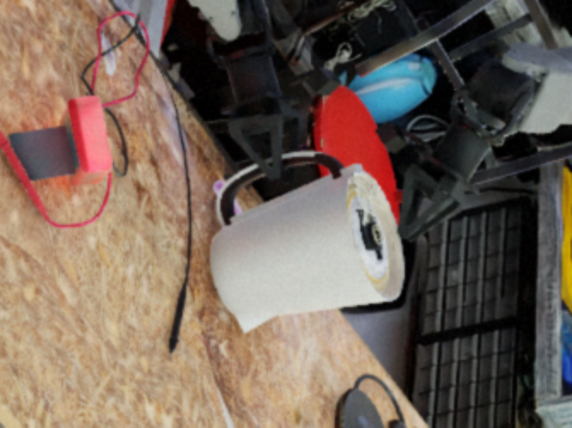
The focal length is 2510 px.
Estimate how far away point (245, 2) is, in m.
3.105
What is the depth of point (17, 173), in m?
2.696
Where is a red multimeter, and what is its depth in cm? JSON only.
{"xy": [84, 159], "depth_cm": 266.4}
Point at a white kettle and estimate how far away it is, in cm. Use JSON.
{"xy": [313, 241], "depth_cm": 300.0}
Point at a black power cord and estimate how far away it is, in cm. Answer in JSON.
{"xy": [367, 375], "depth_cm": 344.3}
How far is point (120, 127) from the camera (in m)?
2.959
